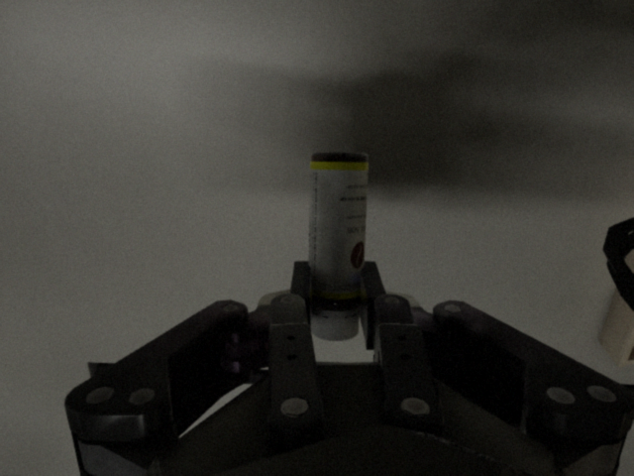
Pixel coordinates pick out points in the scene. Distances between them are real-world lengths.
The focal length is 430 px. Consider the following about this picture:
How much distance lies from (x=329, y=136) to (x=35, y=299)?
0.233 meters

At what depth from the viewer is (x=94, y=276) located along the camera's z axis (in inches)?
11.36

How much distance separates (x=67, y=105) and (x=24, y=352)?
207 mm

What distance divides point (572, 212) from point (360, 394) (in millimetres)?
249

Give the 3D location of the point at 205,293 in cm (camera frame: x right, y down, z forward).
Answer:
(-7.9, 3.9, 30.4)

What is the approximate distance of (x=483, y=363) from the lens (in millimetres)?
134

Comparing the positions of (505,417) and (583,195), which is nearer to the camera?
(505,417)

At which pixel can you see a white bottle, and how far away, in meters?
[326,211], 0.169 meters

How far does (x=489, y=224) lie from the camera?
0.287 m

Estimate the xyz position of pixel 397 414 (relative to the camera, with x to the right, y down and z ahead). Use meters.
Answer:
(0.017, 0.036, 0.088)

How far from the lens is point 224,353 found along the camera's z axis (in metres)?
0.143

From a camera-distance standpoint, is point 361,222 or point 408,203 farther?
point 408,203

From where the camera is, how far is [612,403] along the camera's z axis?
0.317 ft

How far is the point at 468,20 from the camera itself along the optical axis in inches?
8.45

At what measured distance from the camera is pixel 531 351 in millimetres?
116

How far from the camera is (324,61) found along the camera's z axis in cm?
22.1

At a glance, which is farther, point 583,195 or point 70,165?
point 583,195

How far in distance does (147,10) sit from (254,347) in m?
0.168
